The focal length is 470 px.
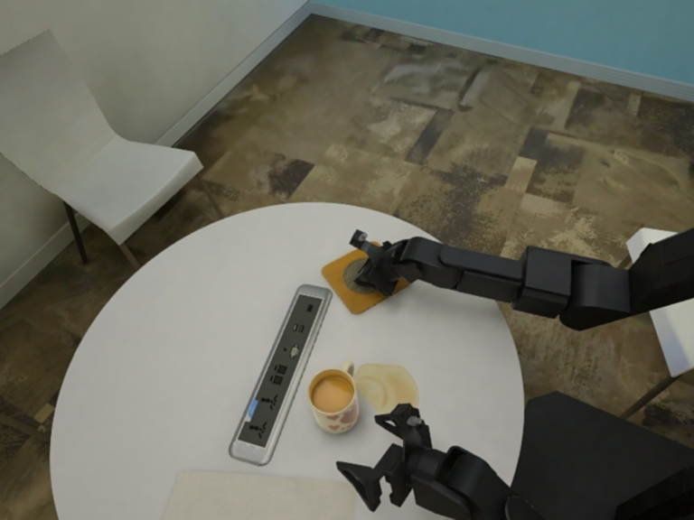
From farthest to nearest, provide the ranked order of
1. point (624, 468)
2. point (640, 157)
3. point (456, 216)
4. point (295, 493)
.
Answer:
point (640, 157), point (456, 216), point (624, 468), point (295, 493)

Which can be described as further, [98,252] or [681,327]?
[98,252]

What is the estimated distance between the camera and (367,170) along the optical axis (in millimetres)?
2347

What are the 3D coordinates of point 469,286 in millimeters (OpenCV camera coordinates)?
(224, 49, 870)

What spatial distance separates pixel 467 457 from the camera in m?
0.631

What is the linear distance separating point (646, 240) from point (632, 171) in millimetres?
985

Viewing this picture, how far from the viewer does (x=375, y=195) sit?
87.94 inches

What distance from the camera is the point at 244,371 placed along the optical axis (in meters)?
0.931

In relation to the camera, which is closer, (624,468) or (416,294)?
(416,294)

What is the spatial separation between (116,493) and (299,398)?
1.130 ft

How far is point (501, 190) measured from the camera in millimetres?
2192

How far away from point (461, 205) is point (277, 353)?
1440 mm

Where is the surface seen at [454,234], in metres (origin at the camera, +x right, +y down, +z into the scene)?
(0.463, -0.111, 2.050)

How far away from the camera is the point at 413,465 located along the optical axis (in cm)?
64.3

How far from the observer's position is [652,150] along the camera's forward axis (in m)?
2.278

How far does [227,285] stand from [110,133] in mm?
1227

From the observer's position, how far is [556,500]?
3.873 feet
